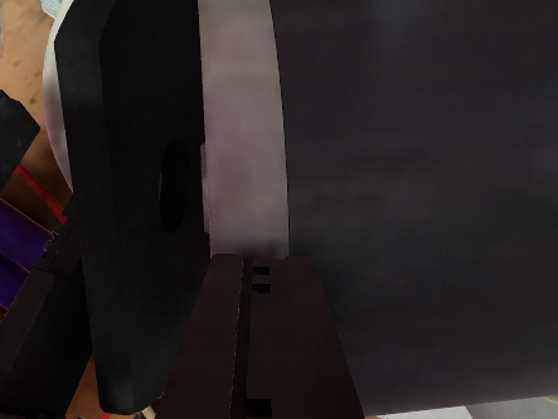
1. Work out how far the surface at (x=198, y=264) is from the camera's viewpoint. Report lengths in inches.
6.0 in
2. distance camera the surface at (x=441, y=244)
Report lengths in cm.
8.1 cm
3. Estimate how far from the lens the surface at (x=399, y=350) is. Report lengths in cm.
8.7 cm
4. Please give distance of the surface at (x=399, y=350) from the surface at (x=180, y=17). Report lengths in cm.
8.3 cm
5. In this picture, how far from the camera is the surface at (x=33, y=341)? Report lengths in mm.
105 mm
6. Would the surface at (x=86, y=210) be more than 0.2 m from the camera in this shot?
Nope
